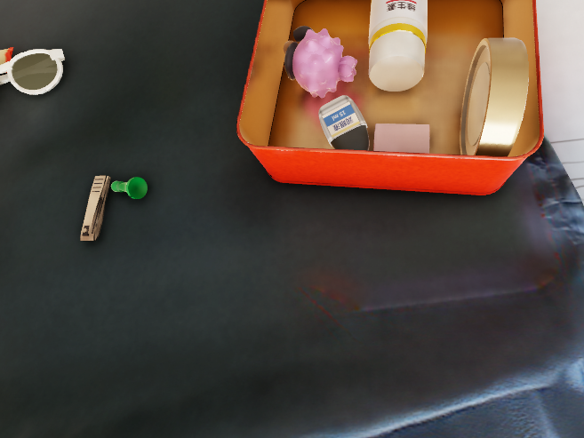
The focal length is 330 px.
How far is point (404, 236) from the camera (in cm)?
22.9
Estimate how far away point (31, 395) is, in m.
0.229
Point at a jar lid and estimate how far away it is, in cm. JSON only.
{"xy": [491, 100], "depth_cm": 17.0}
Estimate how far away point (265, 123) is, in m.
0.250
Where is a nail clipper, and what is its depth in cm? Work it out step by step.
Pixel: (94, 211)
Edges: (88, 241), (103, 176)
Size in the image = √((103 − 88)² + (241 − 176)²) = 67 px
True size ≈ 5.3 cm
Distance = focal length × true size / size in the image = 330 × 5.3 / 67 = 26.1 cm
